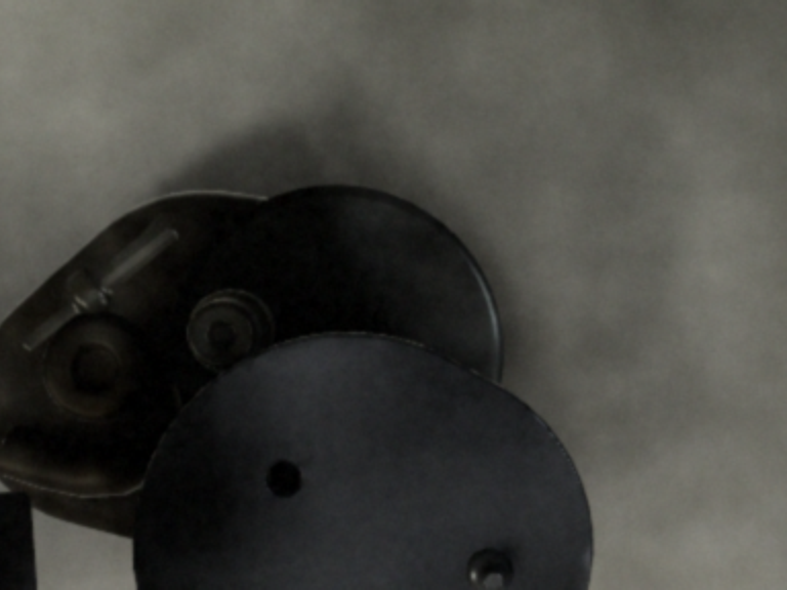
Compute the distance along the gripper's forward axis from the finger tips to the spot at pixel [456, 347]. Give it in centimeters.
1.3 cm.
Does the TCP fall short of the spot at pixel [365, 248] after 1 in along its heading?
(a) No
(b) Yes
a
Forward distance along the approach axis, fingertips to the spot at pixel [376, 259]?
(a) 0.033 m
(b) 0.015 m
b
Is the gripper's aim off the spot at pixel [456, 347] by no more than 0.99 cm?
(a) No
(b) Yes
a
